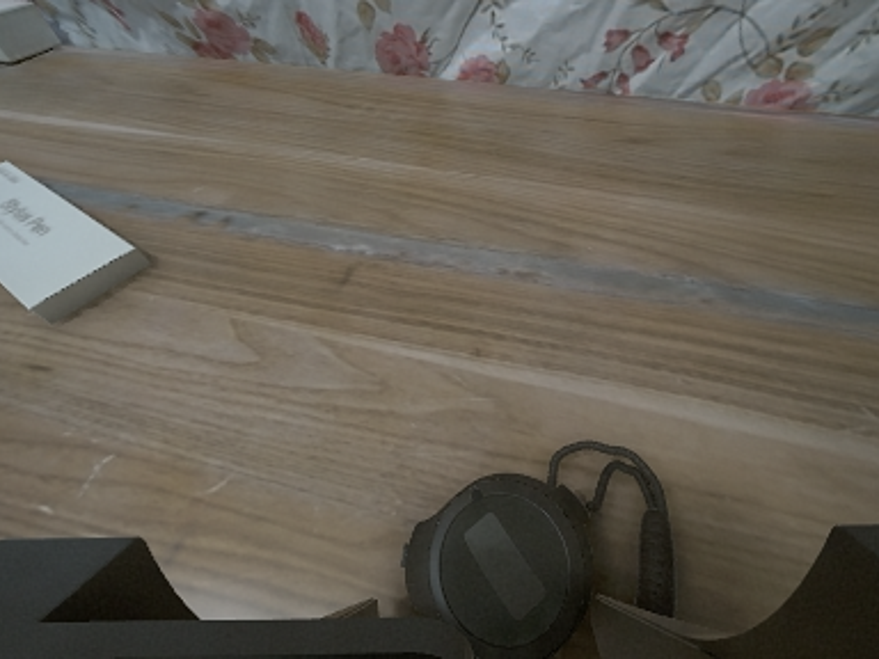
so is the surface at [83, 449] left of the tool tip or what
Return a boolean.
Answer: true
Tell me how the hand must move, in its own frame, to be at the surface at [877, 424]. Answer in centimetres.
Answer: right: 19 cm, up: 4 cm, forward: 6 cm
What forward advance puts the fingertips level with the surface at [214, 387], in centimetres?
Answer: approximately 8 cm
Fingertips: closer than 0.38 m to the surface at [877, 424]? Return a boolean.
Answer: true
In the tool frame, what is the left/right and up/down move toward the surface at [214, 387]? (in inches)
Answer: left: 5 in, up: 2 in
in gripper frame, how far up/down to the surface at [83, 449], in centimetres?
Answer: up: 3 cm
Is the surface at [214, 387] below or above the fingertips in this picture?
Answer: above
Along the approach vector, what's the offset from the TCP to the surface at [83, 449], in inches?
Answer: approximately 2 in
